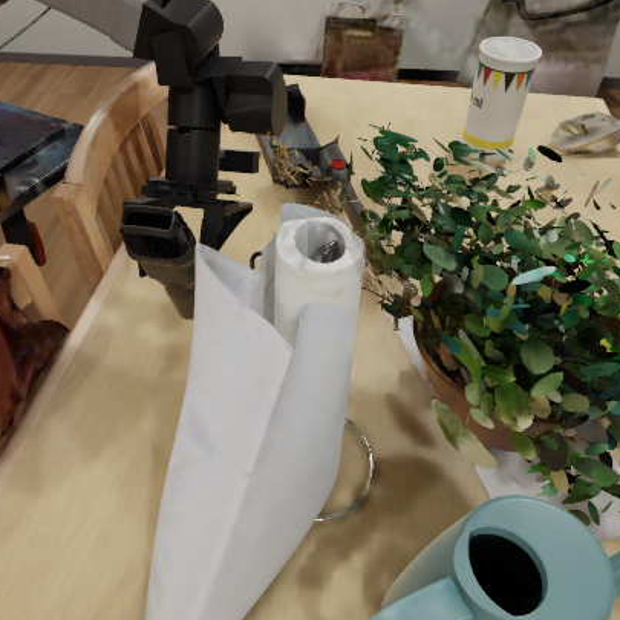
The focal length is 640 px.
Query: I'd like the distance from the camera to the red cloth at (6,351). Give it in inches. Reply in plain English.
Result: Close to 24.8 inches.
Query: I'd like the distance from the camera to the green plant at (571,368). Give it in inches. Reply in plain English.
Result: Close to 25.0 inches.
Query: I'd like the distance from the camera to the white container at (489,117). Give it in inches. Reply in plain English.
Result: Close to 39.3 inches.
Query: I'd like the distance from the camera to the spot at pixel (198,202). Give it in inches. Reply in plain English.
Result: Close to 24.7 inches.
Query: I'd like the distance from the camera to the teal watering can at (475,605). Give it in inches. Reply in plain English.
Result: Close to 16.0 inches.
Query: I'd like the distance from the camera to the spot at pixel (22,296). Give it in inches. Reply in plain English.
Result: Close to 27.4 inches.
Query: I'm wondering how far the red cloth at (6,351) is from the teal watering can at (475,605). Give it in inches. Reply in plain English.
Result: They're about 18.9 inches apart.
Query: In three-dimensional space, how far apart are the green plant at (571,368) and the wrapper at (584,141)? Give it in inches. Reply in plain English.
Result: Roughly 22.6 inches in a straight line.
